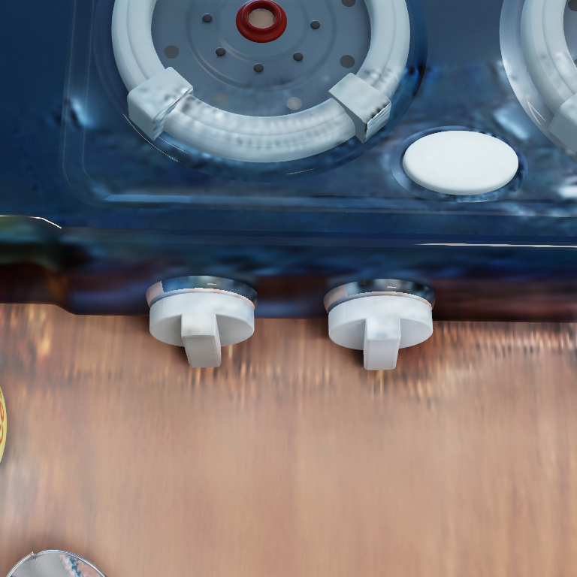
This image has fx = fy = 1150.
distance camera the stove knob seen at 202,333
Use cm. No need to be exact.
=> 29cm from the camera.
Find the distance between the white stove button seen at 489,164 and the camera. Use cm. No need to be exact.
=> It's about 30cm away.
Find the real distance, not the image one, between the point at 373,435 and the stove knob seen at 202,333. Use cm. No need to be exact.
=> It's about 6cm.
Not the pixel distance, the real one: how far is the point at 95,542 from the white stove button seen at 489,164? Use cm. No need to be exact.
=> The distance is about 14cm.
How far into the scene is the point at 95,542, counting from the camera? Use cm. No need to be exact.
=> I'd estimate 30cm.
